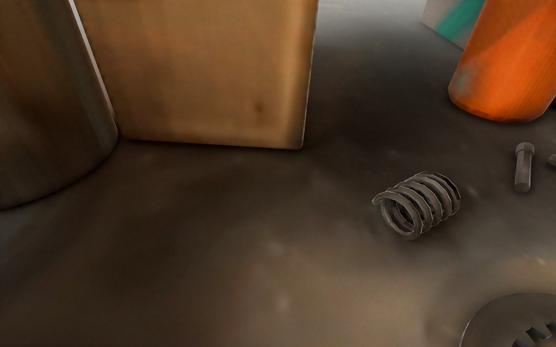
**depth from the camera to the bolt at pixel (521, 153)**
about 16.0 centimetres

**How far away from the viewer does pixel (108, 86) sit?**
about 14.4 centimetres

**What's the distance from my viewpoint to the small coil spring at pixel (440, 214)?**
about 11.1 centimetres

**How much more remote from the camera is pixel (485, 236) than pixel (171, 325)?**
about 3.2 centimetres

